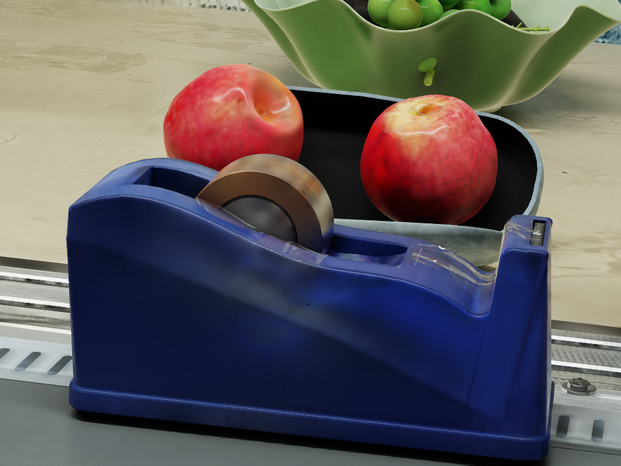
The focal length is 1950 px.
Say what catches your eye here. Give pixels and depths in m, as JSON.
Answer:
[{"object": "red apple", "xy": [458, 163], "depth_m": 0.782}]

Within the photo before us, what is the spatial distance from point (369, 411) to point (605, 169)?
435 millimetres

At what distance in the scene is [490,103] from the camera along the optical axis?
1.076 metres

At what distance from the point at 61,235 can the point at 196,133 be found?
0.070 m

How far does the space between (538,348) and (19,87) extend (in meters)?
0.586

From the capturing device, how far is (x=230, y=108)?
0.801 metres

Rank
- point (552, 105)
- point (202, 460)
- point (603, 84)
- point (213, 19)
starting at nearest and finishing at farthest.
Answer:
point (202, 460)
point (552, 105)
point (603, 84)
point (213, 19)

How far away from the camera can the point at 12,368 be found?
63.9 centimetres

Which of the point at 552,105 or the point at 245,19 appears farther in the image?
the point at 245,19

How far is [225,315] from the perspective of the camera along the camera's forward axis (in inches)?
22.89

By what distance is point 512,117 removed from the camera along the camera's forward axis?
110.5 centimetres

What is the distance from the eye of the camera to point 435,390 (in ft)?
1.893

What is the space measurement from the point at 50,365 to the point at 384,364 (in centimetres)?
12.7

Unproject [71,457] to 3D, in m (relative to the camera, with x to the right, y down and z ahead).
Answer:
(-0.069, 0.065, 0.567)

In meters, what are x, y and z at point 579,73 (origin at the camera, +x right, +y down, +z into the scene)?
(0.175, -0.104, 1.264)

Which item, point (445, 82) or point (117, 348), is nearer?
point (117, 348)

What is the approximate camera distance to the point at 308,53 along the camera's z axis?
107.0cm

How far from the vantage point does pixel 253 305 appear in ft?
1.900
